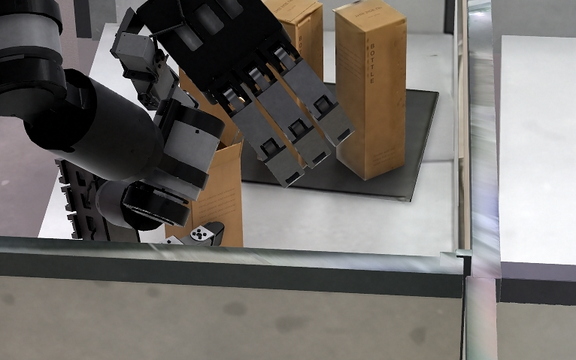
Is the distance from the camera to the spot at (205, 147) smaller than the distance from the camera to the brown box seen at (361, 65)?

yes

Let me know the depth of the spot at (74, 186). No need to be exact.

2.0 m

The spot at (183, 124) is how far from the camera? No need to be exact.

1.8 m

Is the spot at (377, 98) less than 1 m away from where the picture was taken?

no

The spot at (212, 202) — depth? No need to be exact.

2.0 m

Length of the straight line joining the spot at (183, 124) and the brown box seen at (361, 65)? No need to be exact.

0.6 m

